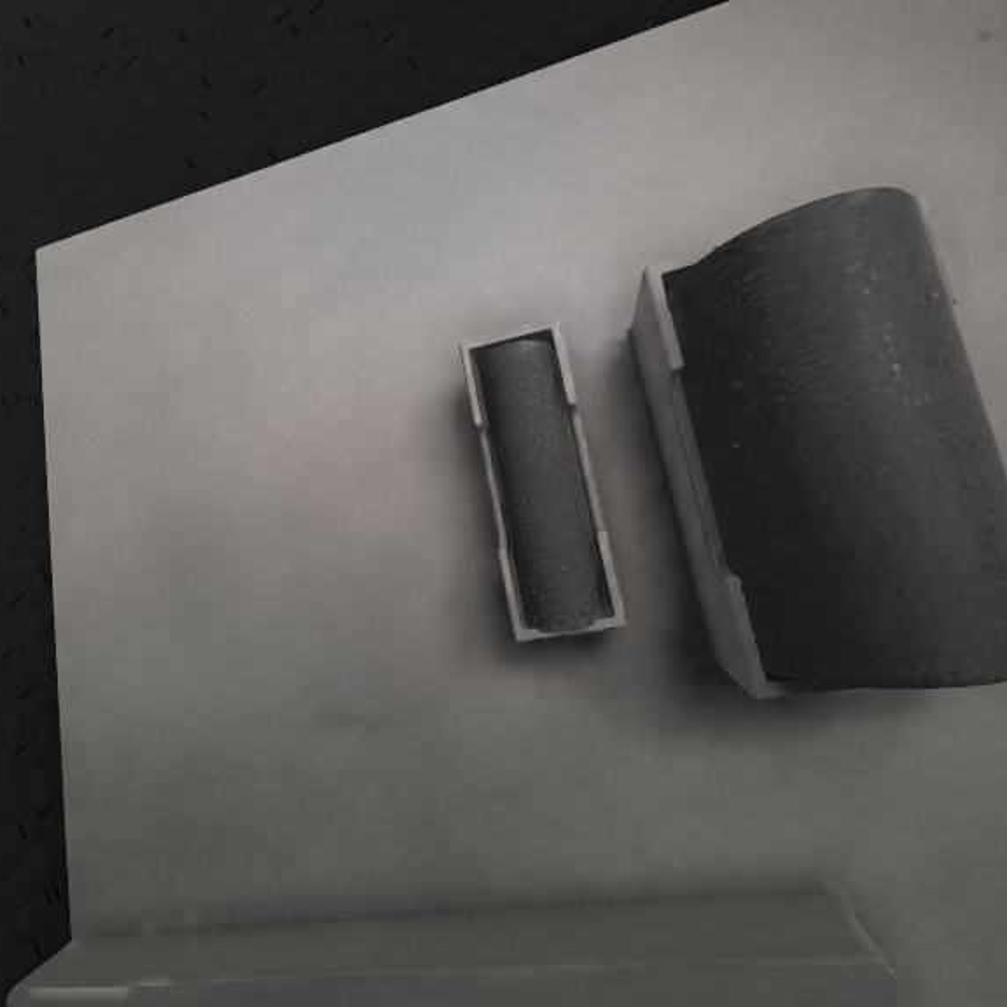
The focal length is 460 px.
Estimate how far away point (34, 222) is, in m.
0.136
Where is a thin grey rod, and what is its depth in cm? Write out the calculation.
Position in the image: (539, 511)
Endpoints: (512, 342), (569, 630)
Size in pixels = √((569 − 512)² + (630 − 342)²) = 294 px
Actual size ≈ 5.0 cm
Distance from the camera = focal length × actual size ÷ size in pixels = 460 × 5.0 ÷ 294 = 7.8 cm
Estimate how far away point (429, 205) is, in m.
0.103
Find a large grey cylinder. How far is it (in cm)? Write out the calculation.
Position in the image: (881, 591)
Endpoints: (769, 220), (923, 688)
Size in pixels = √((923 − 769)² + (688 − 220)²) = 493 px
Actual size ≈ 5.7 cm
Distance from the camera = focal length × actual size ÷ size in pixels = 460 × 5.7 ÷ 493 = 5.3 cm
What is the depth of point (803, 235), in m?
0.056
